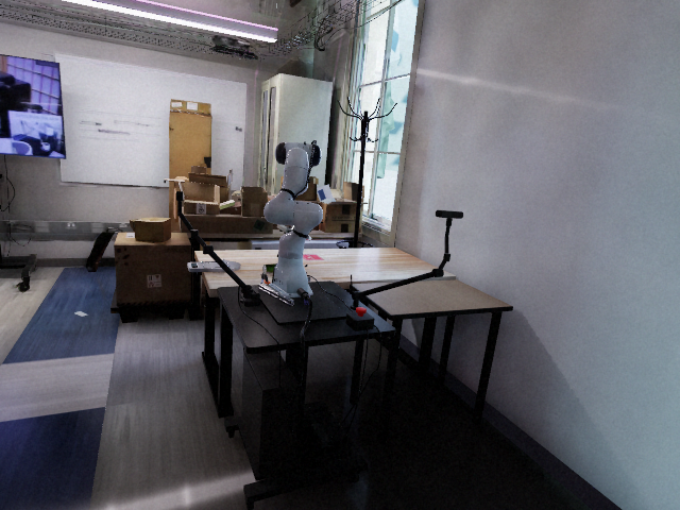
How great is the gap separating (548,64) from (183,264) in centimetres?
274.9

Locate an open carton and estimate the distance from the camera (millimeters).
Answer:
[201,203], 3180 millimeters

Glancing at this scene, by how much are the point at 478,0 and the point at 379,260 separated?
5.467 ft

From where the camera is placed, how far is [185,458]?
191.3 cm

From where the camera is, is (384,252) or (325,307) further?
(384,252)

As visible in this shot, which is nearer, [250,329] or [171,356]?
[250,329]

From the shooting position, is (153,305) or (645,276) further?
(153,305)

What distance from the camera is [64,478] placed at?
68.51 inches

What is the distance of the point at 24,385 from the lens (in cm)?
233.7

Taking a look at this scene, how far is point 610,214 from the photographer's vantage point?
5.736 feet

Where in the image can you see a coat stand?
(363, 140)

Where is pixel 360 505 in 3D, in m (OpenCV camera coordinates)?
(0.087, 1.050, 1.747)

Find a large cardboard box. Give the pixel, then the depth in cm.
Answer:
(147, 270), 317.9 cm

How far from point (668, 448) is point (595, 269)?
0.72 meters

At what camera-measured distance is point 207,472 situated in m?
1.84

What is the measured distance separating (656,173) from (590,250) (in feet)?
1.29

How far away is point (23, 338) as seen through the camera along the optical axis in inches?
111.97

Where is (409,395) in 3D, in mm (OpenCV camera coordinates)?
(433, 875, 2589)

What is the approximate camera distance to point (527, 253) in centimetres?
213.9

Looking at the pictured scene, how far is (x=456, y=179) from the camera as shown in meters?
2.63
